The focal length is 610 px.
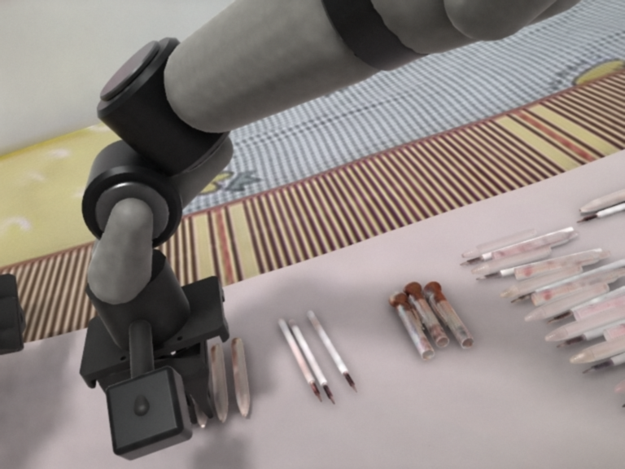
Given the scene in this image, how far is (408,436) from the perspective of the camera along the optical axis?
0.429m

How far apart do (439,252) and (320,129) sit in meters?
0.382

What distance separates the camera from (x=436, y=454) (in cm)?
41.0

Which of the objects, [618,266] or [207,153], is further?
[618,266]

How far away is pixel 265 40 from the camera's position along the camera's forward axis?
0.260m

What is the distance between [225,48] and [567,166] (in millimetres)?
501

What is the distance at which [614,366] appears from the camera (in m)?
0.431

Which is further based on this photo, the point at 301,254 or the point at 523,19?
the point at 301,254

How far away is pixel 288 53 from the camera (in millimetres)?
256

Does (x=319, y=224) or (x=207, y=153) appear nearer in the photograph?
(x=207, y=153)

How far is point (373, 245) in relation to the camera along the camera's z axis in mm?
632

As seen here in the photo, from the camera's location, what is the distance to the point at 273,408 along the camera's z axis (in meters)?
0.481

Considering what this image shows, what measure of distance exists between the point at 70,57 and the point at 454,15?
41.96 inches

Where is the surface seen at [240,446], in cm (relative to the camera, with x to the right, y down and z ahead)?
(-5.4, 16.0, 45.7)

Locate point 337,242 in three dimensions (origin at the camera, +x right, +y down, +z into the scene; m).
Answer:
(0.027, 0.008, 0.653)

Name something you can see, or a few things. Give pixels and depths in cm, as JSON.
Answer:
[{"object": "tapered cylinder", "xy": [536, 252], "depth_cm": 54.2}, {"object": "pen barrel", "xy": [222, 414], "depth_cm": 47.6}]

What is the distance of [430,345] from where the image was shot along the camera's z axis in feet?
1.589

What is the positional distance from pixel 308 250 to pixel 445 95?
1.287 ft
